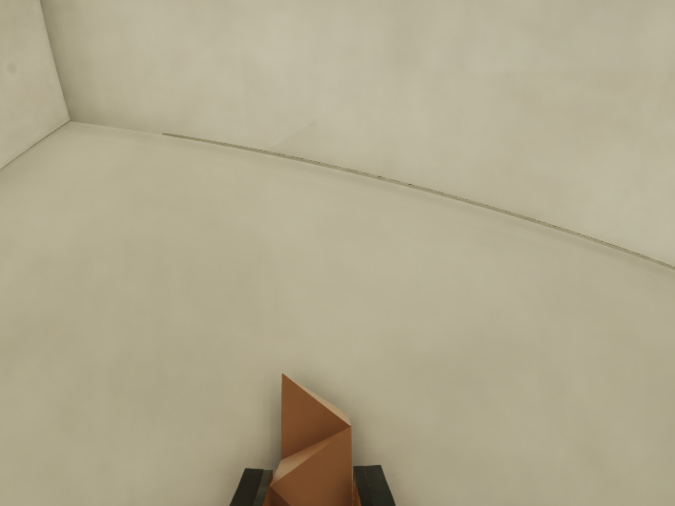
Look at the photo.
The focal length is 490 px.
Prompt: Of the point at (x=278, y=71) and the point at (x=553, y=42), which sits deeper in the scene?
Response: Measured from the camera, the farther of the point at (x=278, y=71) and the point at (x=553, y=42) is the point at (x=278, y=71).

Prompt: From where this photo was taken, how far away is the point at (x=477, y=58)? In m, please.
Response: In camera coordinates, the point at (x=477, y=58) has a depth of 0.192 m.

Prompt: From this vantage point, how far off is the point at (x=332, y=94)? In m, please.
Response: The depth at the point at (x=332, y=94) is 0.231 m.

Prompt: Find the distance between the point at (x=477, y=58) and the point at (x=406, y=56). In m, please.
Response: The real-world distance between the point at (x=477, y=58) and the point at (x=406, y=56) is approximately 0.031 m.

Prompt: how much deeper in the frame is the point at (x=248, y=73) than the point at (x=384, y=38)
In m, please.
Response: In this image, the point at (x=248, y=73) is behind the point at (x=384, y=38) by roughly 0.038 m.

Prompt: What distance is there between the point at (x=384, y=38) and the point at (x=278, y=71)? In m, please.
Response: The straight-line distance between the point at (x=384, y=38) and the point at (x=278, y=71) is 0.059 m.

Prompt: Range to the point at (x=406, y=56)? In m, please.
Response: The camera sees the point at (x=406, y=56) at a depth of 0.204 m.

